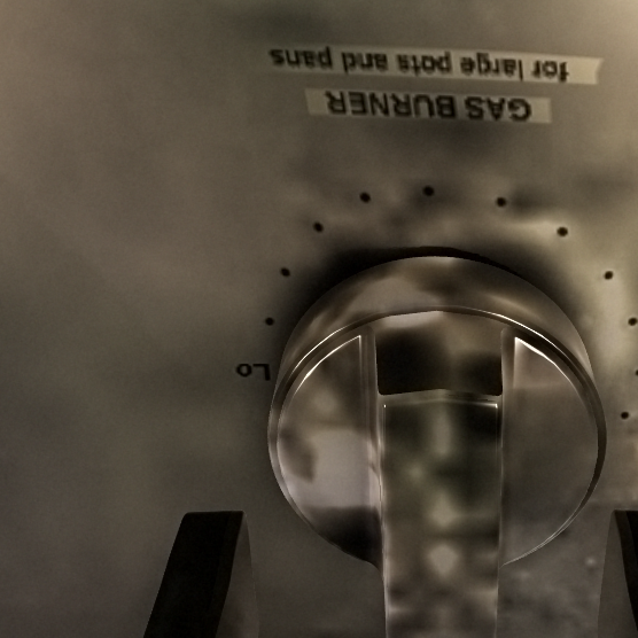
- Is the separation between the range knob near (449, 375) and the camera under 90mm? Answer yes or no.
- no
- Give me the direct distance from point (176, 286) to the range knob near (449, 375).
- about 55mm
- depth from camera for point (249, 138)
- about 148mm
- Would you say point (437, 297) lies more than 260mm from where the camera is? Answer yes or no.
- no
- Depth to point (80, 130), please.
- about 149mm
